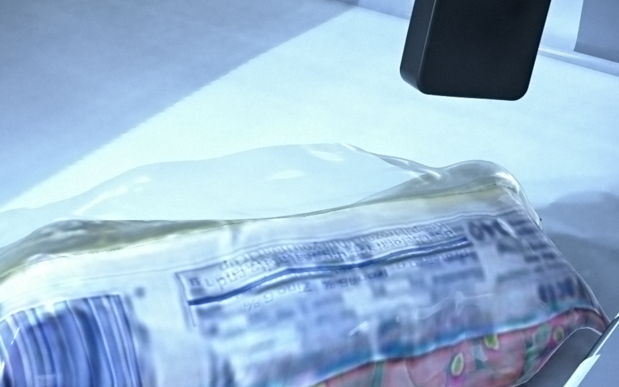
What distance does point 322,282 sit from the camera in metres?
0.281

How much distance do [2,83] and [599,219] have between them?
0.199 m

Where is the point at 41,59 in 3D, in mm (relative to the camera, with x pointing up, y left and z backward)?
(46, 93, -449)

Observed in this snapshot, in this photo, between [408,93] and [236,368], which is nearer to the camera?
[236,368]

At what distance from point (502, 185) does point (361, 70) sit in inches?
5.60

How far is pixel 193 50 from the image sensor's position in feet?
1.509

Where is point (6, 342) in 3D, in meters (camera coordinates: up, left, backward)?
(-0.030, 0.061, -0.259)

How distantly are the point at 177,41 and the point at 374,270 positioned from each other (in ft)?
0.668

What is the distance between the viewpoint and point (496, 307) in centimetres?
29.5

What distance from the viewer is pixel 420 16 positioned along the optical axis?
0.210m

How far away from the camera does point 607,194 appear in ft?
1.275

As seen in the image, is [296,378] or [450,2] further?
[296,378]

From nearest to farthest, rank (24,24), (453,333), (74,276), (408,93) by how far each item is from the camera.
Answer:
(74,276), (453,333), (408,93), (24,24)

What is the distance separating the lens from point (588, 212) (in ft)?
1.244

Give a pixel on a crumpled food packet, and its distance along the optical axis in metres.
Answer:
[89,359], 0.263 metres

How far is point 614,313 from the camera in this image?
33.7 centimetres

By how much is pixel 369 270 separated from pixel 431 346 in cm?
2.2

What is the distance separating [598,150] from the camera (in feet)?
1.352
